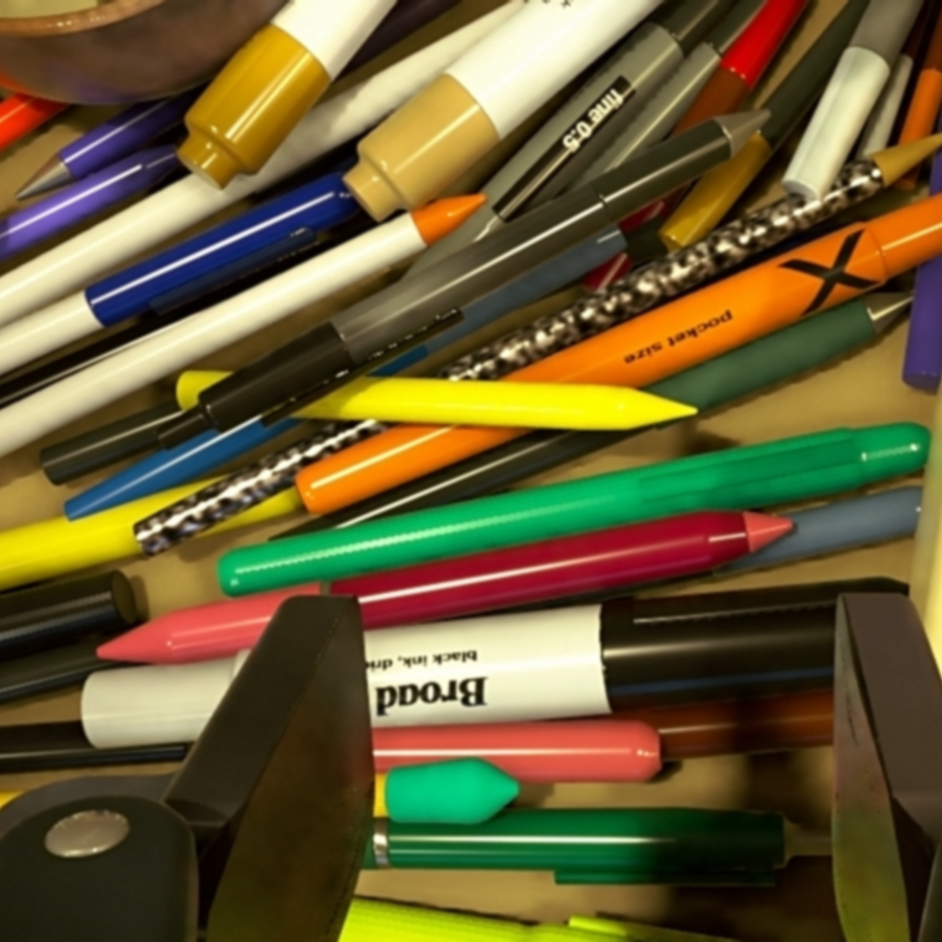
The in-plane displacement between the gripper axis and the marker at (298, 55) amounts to 65 mm to the left and 45 mm up.
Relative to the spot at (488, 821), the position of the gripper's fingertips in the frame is higher.
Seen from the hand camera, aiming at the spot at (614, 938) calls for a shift down.
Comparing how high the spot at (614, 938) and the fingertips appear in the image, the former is lower.
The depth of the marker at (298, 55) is 280 mm.
